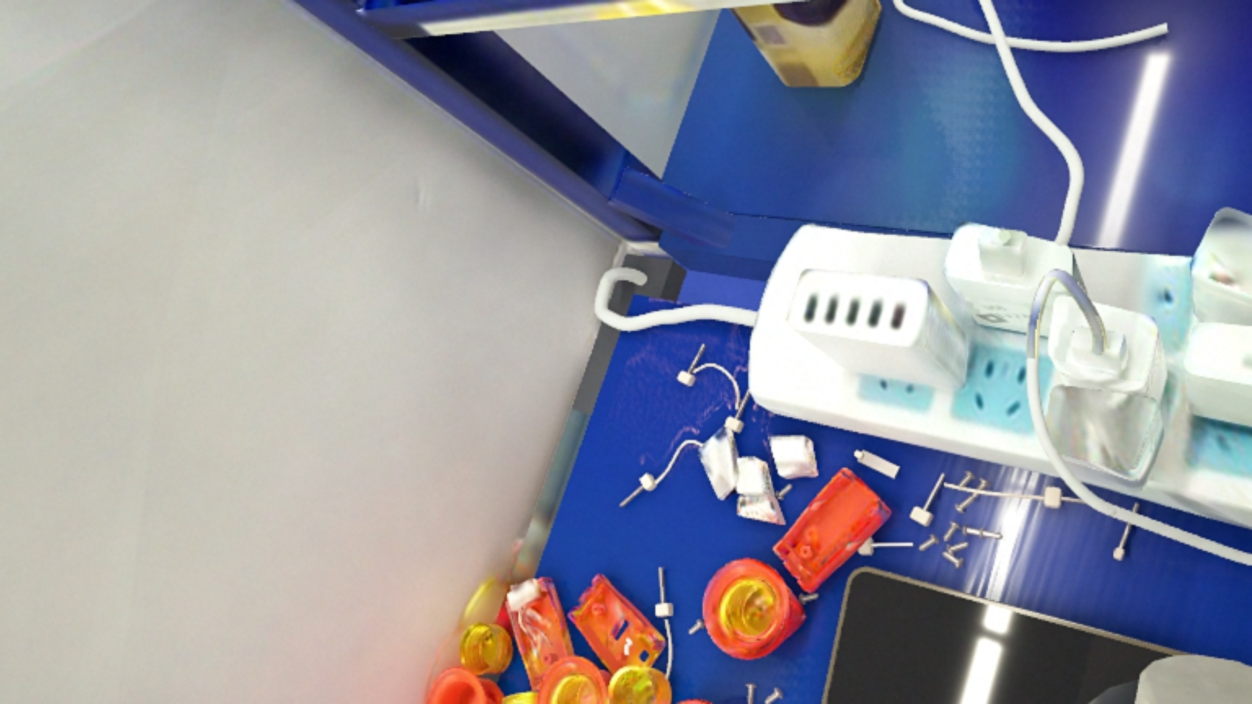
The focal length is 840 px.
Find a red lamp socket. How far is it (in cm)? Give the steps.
Pixel: (742, 603)
Opposite edges: (715, 572), (778, 645)
Span in pixels = sqrt((778 - 715)**2 + (645 - 572)**2) = 96 px
Actual span ~ 4.3 cm
Distance from the camera = focal length * actual span / span in pixels = 840 * 4.3 / 96 = 37.6 cm
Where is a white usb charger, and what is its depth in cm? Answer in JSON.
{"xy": [915, 331], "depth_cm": 30.9}
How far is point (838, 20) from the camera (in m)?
0.426
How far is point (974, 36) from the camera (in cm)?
42.5
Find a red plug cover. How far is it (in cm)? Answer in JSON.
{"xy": [603, 616], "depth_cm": 44.4}
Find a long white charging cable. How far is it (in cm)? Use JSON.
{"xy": [1083, 492], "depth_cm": 27.3}
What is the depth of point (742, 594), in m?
0.401
